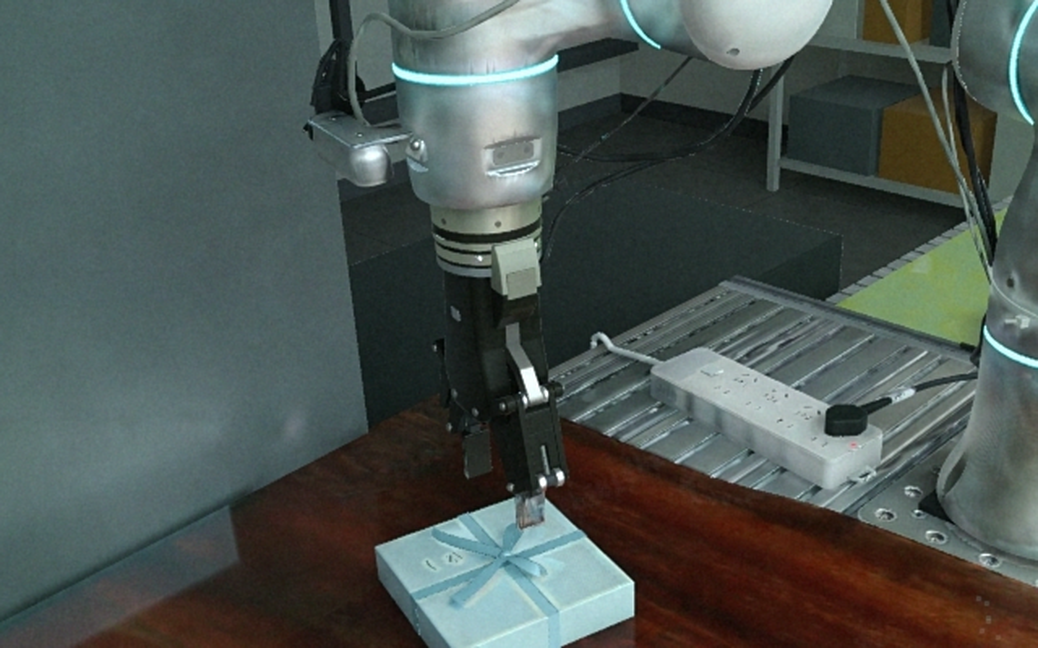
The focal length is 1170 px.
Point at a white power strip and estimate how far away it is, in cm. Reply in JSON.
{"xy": [754, 404], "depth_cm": 110.8}
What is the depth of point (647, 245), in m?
1.73
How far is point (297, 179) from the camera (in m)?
1.02
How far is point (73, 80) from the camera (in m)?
0.85
